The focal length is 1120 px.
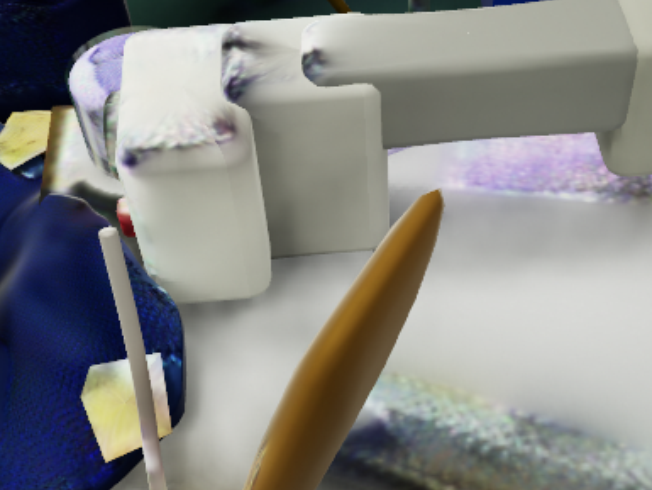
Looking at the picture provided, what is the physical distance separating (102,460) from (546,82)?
18.48 inches

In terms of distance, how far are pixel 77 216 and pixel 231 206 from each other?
21.8 centimetres

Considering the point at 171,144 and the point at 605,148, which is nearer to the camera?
the point at 171,144

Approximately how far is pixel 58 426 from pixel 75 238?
18.2 cm

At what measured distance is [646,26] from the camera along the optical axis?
90.0 centimetres

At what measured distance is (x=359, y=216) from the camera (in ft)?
3.298

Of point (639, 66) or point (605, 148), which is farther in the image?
point (605, 148)

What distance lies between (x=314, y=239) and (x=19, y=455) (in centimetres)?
31.5

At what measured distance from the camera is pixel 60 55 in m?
1.279

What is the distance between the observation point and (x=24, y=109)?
4.258 feet

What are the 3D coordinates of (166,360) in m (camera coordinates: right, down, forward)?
(-0.131, 0.095, 0.929)

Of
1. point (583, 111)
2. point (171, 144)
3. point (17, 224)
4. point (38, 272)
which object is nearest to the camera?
point (171, 144)

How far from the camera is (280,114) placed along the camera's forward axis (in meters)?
0.907

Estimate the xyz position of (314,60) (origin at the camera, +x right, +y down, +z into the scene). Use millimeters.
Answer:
(-9, -148, 902)

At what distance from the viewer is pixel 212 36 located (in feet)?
3.138

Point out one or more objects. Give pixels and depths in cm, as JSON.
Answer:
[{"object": "pale yellow scrap", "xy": [26, 144], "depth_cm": 122.1}]

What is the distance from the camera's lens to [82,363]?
0.957 m

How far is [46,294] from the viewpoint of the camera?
1.006m
